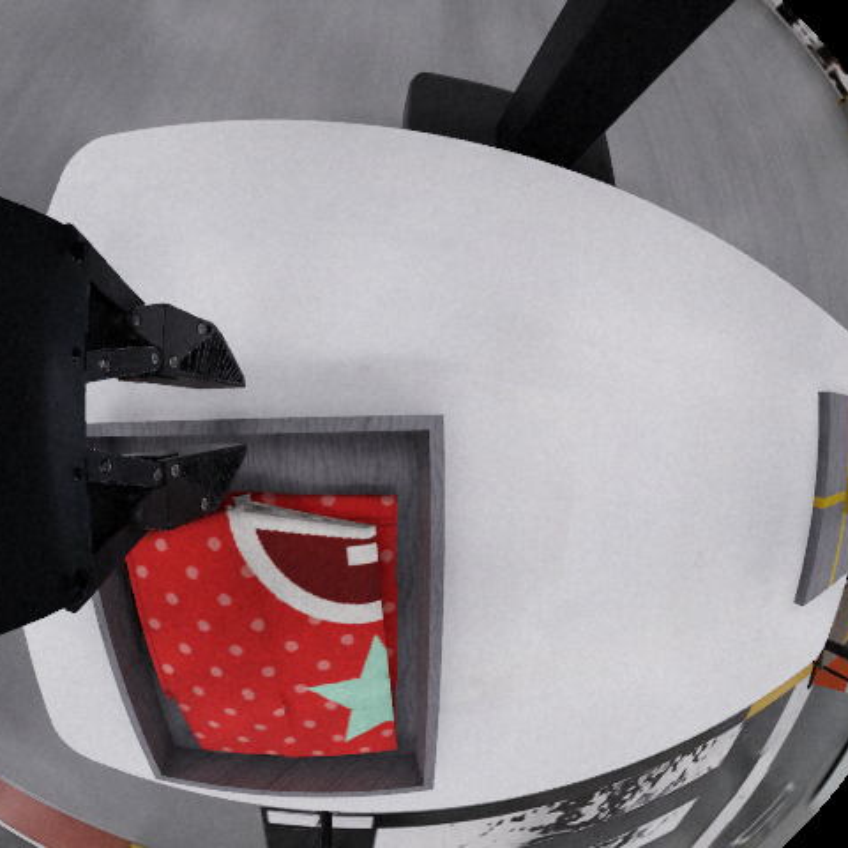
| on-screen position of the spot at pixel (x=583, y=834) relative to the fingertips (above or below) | below |
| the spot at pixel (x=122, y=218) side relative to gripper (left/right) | left |
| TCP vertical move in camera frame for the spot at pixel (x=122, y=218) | up |
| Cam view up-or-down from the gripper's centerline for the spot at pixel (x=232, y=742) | down |
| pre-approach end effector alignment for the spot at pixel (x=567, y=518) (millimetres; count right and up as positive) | +207, -73 |
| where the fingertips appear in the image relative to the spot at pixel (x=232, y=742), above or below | above |
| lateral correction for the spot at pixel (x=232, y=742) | left |
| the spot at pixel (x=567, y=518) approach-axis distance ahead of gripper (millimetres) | 91 |
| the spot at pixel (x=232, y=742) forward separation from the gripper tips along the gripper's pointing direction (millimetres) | 27 |
